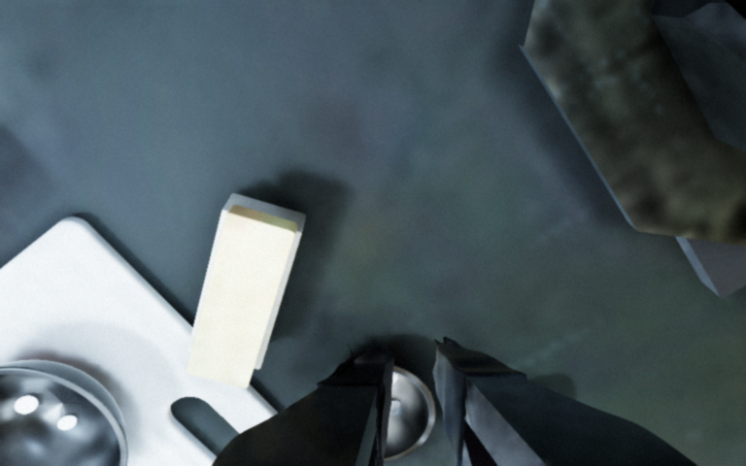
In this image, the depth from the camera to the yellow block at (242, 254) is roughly 22.8 centimeters.
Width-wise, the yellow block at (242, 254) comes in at 3.2 centimeters.
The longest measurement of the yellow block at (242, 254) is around 7.8 centimeters.
